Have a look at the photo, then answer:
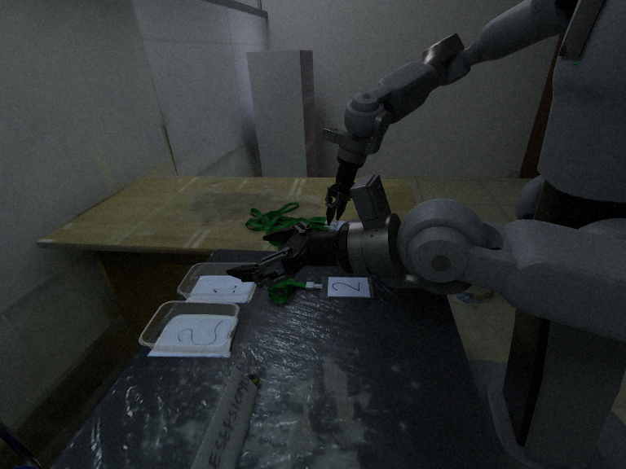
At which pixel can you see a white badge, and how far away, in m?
(338, 283), 0.743 m

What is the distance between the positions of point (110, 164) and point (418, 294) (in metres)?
1.283

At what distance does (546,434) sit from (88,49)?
180.9 cm

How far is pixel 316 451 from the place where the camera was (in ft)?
1.424

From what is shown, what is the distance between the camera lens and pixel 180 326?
2.119 ft

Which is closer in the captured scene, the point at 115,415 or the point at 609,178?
the point at 609,178

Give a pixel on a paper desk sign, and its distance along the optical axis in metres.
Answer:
(222, 432), 0.420 metres

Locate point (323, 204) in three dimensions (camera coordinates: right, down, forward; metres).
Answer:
(0.037, -0.107, 1.139)

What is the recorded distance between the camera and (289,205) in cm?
114.4

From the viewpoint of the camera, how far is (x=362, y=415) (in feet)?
1.555

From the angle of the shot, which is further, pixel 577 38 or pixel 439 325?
pixel 439 325

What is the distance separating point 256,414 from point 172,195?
40.26 inches

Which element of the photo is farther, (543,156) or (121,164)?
(121,164)

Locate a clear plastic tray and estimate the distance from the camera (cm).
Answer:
[212, 322], 65.2 cm

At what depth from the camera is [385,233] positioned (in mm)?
361

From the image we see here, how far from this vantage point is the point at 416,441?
43.9 centimetres

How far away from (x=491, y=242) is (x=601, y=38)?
0.966ft

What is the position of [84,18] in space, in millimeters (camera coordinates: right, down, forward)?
(-831, -786, 1153)

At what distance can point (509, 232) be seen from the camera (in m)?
0.348

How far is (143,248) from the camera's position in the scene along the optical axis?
0.942 metres
